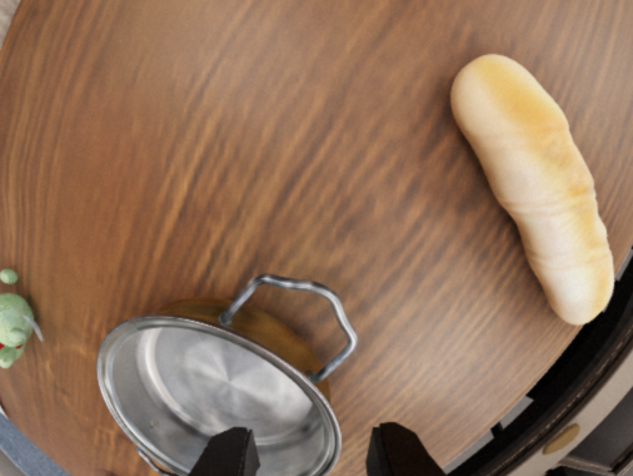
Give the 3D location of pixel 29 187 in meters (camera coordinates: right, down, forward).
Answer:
(-0.146, -0.026, 0.113)

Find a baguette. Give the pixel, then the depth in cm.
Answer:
(532, 139), 6.8 cm

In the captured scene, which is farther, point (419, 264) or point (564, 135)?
point (419, 264)

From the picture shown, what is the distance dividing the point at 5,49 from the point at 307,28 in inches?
7.03

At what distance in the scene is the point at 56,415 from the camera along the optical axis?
0.16 metres

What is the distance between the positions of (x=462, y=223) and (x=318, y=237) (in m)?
0.05

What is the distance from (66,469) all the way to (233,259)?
0.35 meters

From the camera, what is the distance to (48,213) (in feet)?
0.38

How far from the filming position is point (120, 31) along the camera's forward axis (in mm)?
92

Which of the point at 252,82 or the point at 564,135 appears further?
the point at 252,82

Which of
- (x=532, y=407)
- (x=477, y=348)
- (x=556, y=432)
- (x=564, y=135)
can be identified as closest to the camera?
(x=564, y=135)

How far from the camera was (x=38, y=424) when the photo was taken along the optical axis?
179mm

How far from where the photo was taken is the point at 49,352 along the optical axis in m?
0.14

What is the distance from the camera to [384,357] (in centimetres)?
11.7

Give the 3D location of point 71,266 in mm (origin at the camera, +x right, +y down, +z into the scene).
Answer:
(-119, 14, 122)

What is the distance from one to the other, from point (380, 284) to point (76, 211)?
5.24 inches

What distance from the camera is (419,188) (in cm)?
9.9

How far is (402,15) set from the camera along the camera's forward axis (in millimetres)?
84

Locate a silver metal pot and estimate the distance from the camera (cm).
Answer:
(202, 386), 12.9 cm
